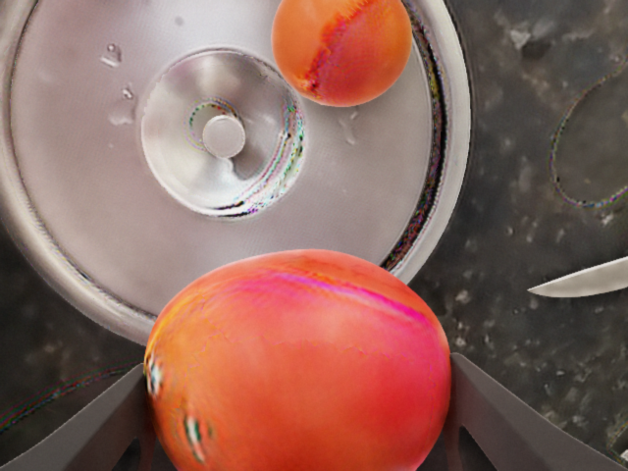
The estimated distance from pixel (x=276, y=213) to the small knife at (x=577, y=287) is 15 centimeters.
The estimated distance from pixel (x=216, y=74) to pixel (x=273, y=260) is 16 centimeters.
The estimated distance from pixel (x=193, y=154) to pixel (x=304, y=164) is 6 centimeters.
